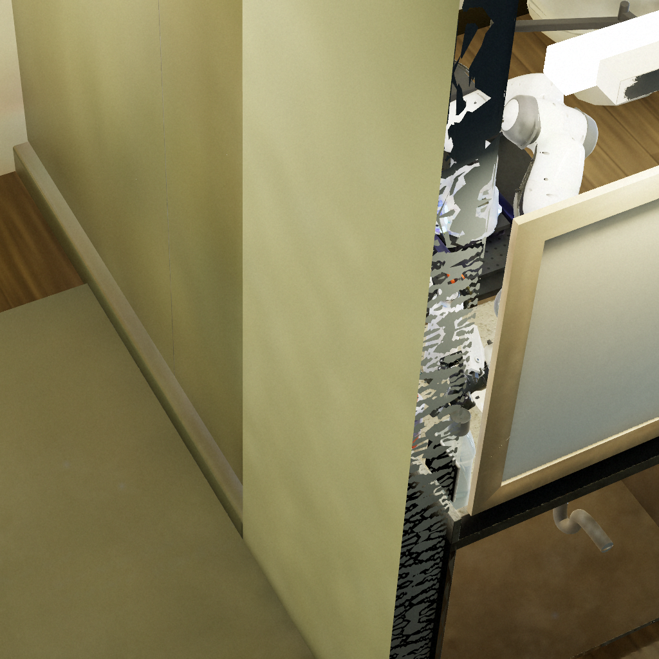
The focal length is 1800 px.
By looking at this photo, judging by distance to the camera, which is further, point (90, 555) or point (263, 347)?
point (90, 555)

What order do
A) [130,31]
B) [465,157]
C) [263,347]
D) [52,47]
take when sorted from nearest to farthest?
[465,157] → [263,347] → [130,31] → [52,47]

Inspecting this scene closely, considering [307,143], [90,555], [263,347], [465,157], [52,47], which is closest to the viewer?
[465,157]

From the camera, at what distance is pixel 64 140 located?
5.289 meters

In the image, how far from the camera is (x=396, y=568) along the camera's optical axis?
375.2 cm

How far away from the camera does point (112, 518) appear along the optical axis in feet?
15.715

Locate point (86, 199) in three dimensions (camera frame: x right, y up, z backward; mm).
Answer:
(-711, 380, -5280)

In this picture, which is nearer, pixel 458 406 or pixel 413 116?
pixel 413 116

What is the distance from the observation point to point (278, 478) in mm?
4292

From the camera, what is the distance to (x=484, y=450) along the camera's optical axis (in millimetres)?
3570

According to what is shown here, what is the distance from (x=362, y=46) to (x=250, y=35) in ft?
1.663

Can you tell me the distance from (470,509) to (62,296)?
2007 millimetres

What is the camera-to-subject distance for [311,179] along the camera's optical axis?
11.363 ft

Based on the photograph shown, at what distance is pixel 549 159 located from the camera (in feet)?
12.207

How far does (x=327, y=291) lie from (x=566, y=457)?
2.057 feet

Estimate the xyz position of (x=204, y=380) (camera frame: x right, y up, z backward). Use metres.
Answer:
(-0.332, -0.134, -4.788)

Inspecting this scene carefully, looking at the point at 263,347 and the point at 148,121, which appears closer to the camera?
the point at 263,347

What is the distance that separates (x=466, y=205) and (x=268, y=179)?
75.0 centimetres

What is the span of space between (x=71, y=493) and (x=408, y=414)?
1.684 meters

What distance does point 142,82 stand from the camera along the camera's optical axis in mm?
4413

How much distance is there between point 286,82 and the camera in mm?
3415

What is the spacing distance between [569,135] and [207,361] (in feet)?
4.336

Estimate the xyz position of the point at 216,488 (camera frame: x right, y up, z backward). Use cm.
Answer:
(-30.2, -42.6, -482.8)
